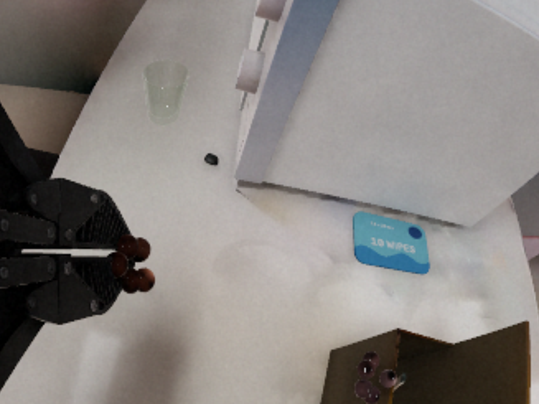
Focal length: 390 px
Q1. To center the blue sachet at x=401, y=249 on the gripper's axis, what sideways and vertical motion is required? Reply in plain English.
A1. About 0.210 m right and 0.011 m up.

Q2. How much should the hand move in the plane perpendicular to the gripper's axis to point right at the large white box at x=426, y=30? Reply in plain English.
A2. I'd say 0.185 m right and 0.154 m up.

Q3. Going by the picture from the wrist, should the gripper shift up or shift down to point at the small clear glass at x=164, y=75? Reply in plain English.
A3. Up, toward the small clear glass at x=164, y=75.

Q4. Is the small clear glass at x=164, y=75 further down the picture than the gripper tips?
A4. No.

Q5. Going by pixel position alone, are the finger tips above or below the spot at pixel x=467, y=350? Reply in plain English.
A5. The finger tips appear above the spot at pixel x=467, y=350 in the 2D image.

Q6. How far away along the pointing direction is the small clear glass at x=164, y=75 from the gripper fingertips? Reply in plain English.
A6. Approx. 0.179 m.

